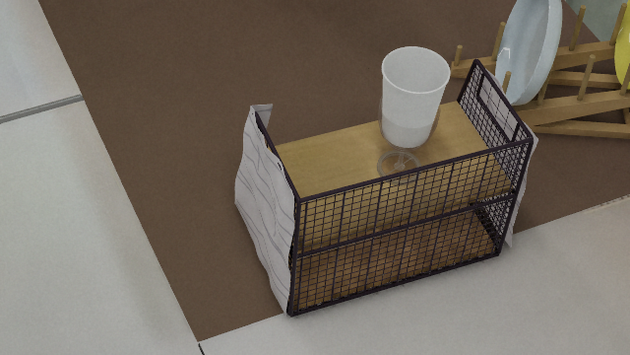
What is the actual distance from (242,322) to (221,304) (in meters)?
0.04

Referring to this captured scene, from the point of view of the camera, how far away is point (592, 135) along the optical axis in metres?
1.67

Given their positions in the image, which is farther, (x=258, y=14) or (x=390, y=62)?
(x=258, y=14)

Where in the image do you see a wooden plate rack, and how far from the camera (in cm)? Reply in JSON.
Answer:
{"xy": [568, 106], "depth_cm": 162.6}

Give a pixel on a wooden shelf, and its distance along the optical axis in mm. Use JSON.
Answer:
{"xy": [365, 221], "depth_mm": 1356}

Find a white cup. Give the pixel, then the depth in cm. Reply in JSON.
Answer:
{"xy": [419, 74], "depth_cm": 133.7}

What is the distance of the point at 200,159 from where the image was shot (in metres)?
1.59

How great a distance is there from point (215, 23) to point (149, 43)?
113 mm

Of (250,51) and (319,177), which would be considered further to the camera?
(250,51)

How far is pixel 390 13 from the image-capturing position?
1.83 meters

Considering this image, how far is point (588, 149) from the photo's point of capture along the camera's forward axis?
165.2cm

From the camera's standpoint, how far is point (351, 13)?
1825mm

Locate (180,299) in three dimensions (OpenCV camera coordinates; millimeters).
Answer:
(-170, 154, 1434)

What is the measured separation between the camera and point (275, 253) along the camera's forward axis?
4.549 feet

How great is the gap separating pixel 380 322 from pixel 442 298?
92 millimetres

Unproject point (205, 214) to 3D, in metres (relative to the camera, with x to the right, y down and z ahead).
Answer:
(-0.148, 0.050, 1.528)

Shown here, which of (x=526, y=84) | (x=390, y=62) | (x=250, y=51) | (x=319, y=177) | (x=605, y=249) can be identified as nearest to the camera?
(x=390, y=62)

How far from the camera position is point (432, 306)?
4.764 ft

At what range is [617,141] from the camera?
1.67 m

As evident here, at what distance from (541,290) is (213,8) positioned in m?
0.70
